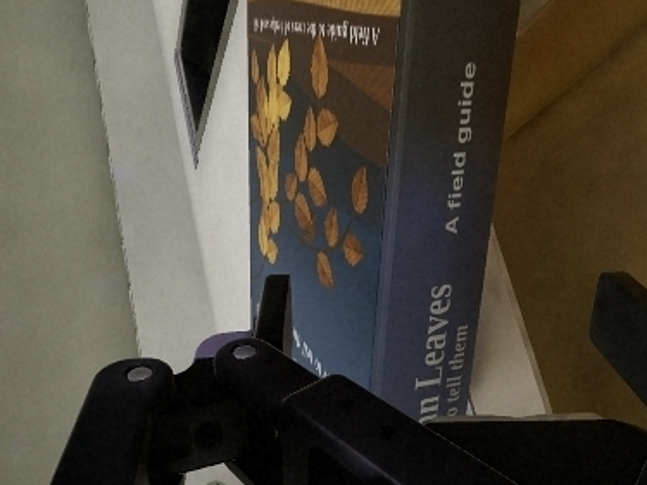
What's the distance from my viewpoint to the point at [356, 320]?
~0.249 meters

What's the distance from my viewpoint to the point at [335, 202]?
~0.257 meters

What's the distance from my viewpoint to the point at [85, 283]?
~0.800 meters

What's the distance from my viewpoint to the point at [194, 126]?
~0.760 meters

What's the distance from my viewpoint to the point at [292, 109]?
~0.294 meters

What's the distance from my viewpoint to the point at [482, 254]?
~0.226 meters

